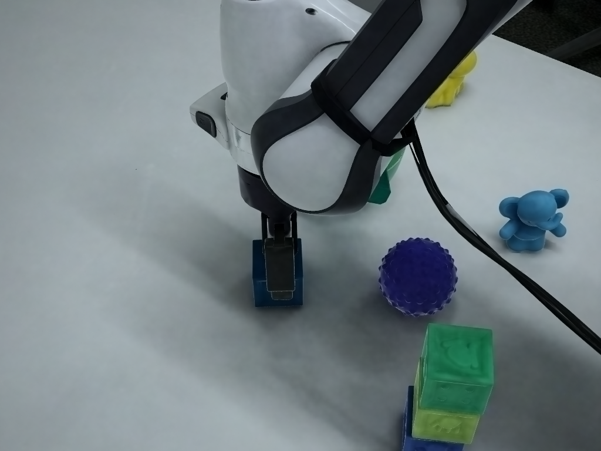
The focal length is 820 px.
Tell me how far into the scene the green cube located at (448, 347) sits, measured from the camera. 27.0 inches.
What's the camera depth reading for the purple ball located at (422, 282)? I'd estimate 33.0 inches.
Which one's nearer, the light green block located at (453, 432) or the spot at (206, 261)? Closer: the light green block located at (453, 432)
Can you tell me which is farther away, the spot at (39, 38) or the spot at (537, 165)? The spot at (39, 38), I'd say.
